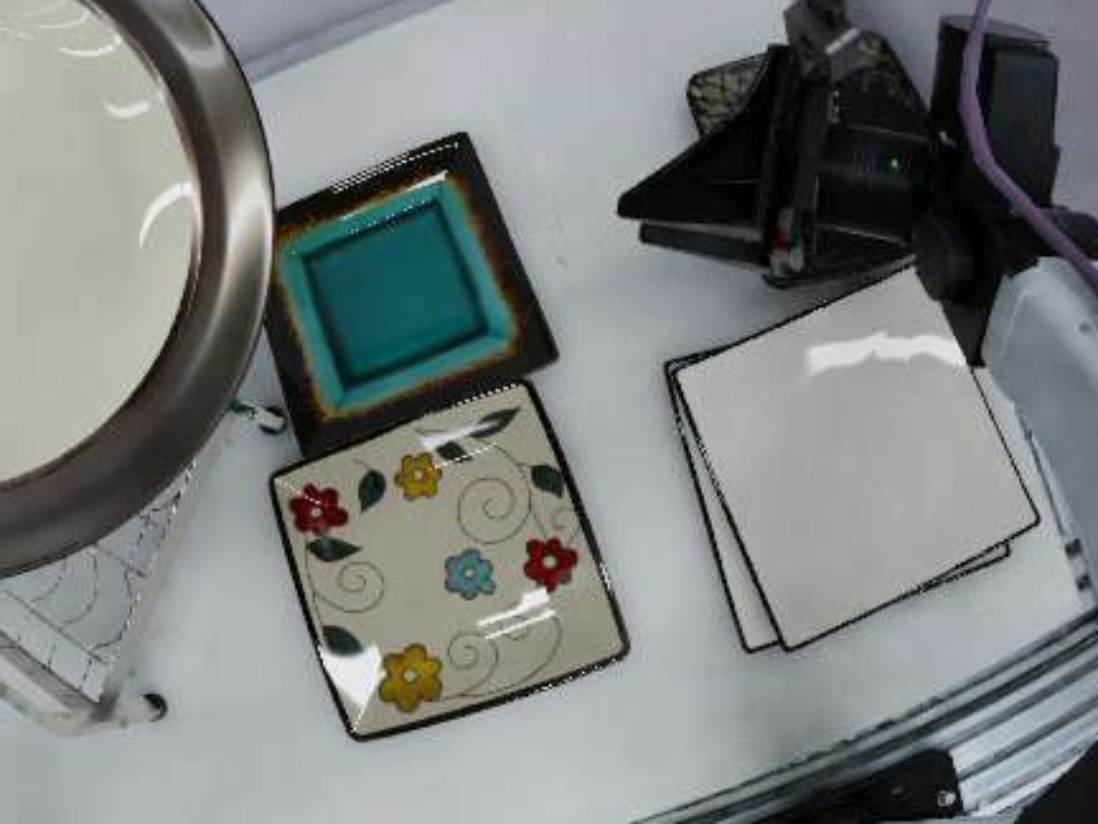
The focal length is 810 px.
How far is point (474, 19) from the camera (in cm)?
69.7
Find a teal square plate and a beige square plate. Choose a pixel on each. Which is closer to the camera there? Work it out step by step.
Teal square plate: pixel (425, 242), depth: about 63.6 cm
Beige square plate: pixel (438, 530), depth: about 56.8 cm
Comparison: 56.8 < 63.6
Closer: beige square plate
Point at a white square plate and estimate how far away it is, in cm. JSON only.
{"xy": [888, 441], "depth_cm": 51.6}
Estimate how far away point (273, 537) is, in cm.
61.3
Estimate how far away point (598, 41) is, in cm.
66.5
